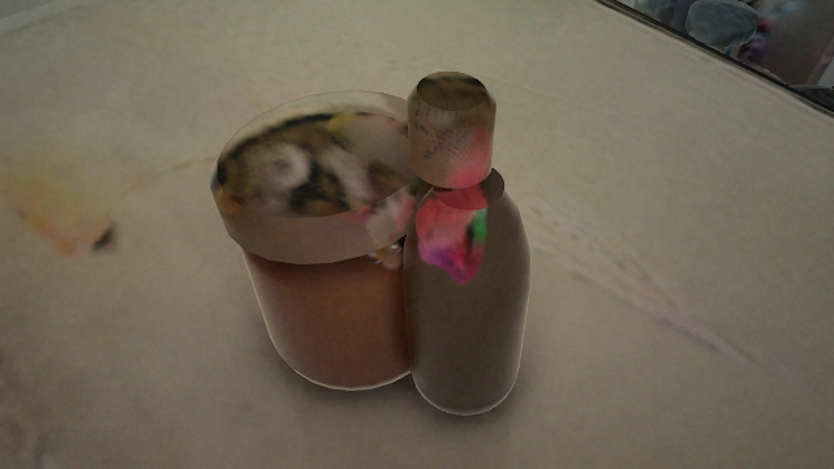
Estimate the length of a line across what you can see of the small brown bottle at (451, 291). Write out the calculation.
Physical span ~ 3.8 cm
Edges: (403, 291), (530, 291)
Span in the image = 530 - 403 = 127 px
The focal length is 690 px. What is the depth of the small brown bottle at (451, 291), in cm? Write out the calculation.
Distance from the camera = focal length * physical span / span in the image = 690 * 3.8 / 127 = 20.6 cm
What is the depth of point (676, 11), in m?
0.724
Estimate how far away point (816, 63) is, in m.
0.672
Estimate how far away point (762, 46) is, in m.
0.732
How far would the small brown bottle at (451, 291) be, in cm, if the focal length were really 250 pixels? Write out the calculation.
Distance from the camera = focal length * physical span / span in the image = 250 * 3.8 / 127 = 7.5 cm
